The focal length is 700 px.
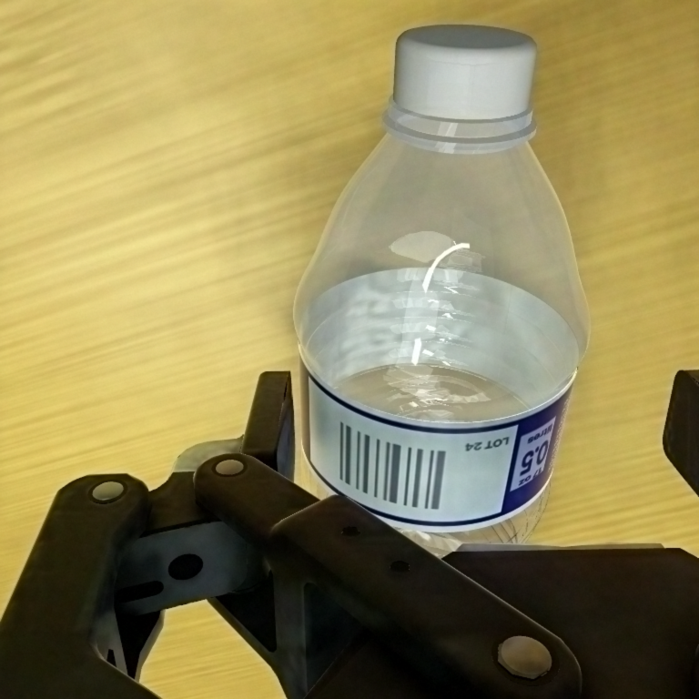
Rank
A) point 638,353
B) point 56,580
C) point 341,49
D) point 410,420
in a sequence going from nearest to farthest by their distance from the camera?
point 56,580
point 410,420
point 341,49
point 638,353

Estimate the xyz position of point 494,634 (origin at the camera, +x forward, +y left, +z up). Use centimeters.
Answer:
(7.6, -1.6, -3.1)

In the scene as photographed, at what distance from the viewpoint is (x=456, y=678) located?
0.073 meters

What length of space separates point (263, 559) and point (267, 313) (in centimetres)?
9.3

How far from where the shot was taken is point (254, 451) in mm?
123

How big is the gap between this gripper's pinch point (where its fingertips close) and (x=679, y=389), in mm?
46

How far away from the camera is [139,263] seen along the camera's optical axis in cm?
18.9

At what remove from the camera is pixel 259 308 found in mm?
198

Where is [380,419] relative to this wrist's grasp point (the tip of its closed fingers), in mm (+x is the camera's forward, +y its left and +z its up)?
(-31, 24, -7)

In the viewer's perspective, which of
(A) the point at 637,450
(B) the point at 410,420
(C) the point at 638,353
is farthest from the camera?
(A) the point at 637,450

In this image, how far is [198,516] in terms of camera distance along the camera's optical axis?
11.1cm

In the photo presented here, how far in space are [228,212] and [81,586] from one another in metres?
0.113

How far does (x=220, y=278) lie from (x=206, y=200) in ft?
0.074

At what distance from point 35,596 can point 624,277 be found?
0.166 m

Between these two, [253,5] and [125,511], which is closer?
[125,511]

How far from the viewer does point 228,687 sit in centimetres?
30.8

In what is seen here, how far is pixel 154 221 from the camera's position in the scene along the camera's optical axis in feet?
0.598

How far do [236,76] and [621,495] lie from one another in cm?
18.6

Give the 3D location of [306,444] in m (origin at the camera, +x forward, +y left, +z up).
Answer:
(0.170, 0.011, -0.023)

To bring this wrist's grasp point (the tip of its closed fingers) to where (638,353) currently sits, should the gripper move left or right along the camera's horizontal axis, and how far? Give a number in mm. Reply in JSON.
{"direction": "right", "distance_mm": 56}

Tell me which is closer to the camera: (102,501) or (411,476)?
(102,501)

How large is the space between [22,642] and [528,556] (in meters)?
0.065

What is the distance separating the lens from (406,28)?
157 millimetres

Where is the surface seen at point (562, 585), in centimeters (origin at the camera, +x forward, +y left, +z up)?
(9.1, -2.8, -3.1)

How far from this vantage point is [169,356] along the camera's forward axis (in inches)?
8.13

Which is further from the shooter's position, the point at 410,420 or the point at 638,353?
the point at 638,353

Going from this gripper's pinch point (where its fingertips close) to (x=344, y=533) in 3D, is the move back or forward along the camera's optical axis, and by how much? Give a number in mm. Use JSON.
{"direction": "back", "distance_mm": 81}
